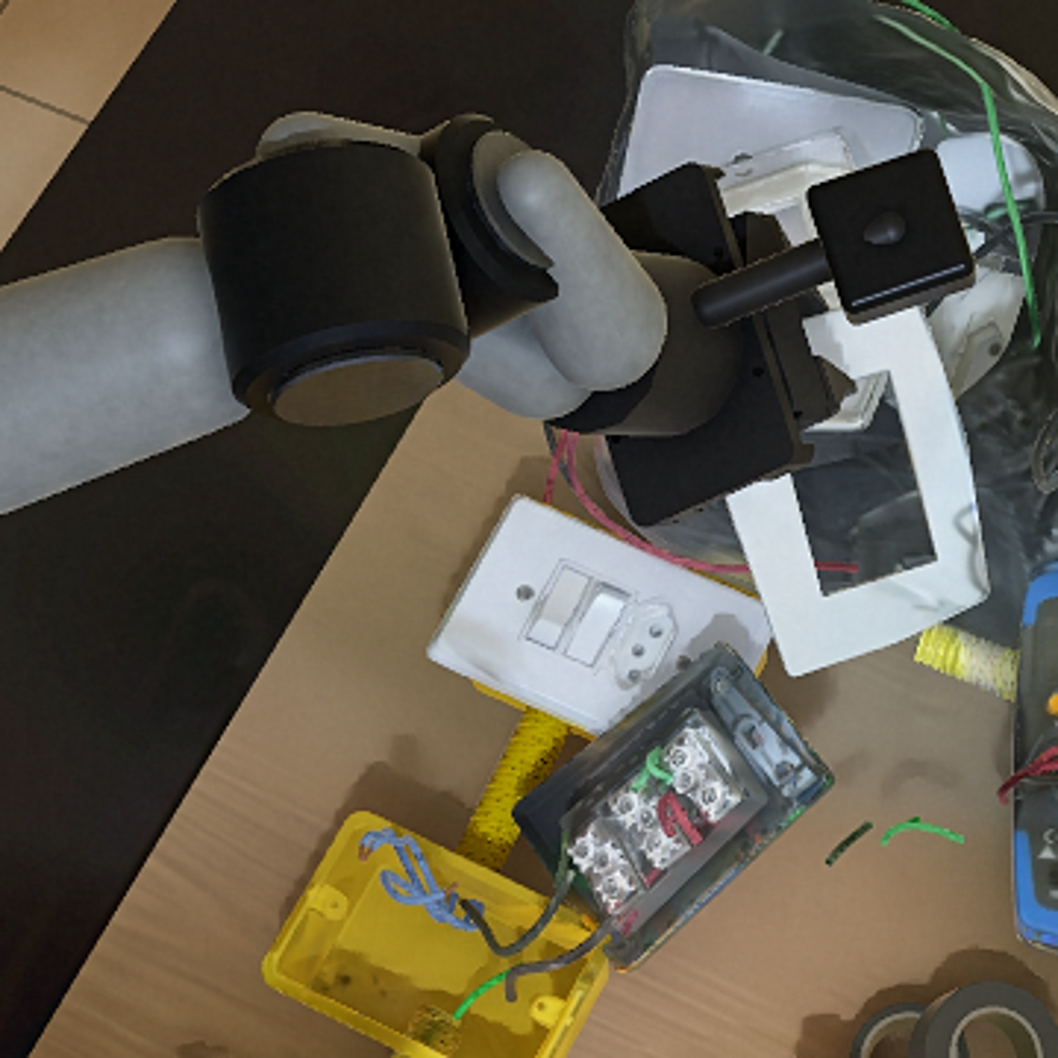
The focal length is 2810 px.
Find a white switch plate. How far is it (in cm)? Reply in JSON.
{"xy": [492, 595], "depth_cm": 102.7}
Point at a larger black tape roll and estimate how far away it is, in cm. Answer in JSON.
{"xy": [1024, 1024], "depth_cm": 99.2}
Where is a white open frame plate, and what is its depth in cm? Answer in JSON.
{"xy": [944, 459], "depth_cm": 97.4}
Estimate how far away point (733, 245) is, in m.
0.879
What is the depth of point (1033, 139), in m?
1.024
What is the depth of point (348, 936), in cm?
103.0
